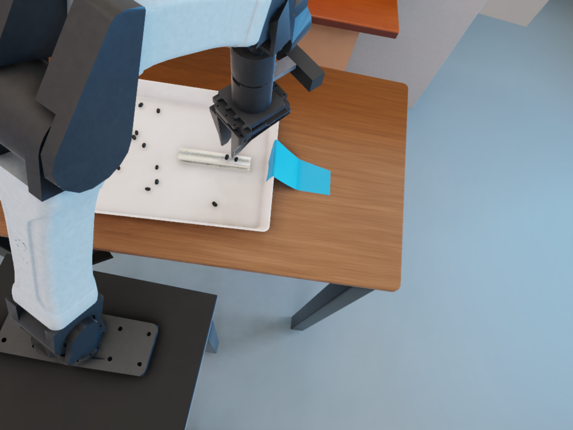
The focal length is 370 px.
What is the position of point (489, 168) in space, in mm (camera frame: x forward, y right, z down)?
(1676, 928, -214)

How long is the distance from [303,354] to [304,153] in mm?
812

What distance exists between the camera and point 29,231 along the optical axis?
28.2 cm

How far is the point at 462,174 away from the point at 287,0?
148.6cm

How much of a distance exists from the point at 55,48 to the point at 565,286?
184.5cm

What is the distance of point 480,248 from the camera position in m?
1.504

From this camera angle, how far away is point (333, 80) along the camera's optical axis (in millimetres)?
763

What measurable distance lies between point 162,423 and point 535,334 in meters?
1.442

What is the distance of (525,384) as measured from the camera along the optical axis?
1.310m

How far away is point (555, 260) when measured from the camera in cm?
153.3

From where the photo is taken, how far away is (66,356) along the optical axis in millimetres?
415

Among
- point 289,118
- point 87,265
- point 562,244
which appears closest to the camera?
point 87,265

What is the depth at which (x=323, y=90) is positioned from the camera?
2.456 feet

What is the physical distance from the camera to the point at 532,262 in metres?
1.514

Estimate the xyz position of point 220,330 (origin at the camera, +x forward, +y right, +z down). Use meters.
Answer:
(1.234, -0.223, 0.387)

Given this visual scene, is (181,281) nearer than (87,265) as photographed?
No

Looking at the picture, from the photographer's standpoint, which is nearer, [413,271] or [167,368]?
[167,368]

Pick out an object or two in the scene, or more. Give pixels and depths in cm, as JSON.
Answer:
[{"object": "silver grey aluminium bar", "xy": [203, 159], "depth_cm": 62.0}, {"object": "blue strip", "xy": [278, 158], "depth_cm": 63.5}]
